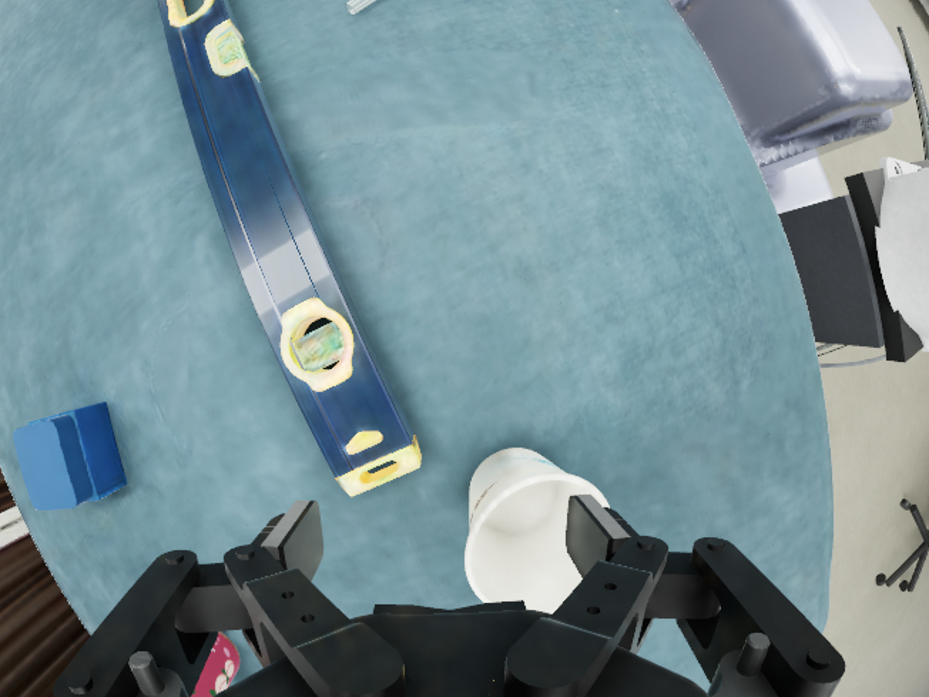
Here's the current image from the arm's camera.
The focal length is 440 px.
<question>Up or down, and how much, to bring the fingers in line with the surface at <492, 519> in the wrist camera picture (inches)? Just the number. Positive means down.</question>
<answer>1.9</answer>
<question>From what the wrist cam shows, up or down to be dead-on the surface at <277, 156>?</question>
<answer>up</answer>
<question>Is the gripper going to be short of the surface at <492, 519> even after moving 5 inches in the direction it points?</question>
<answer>no</answer>
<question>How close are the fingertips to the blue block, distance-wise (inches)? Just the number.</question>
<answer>9.7</answer>
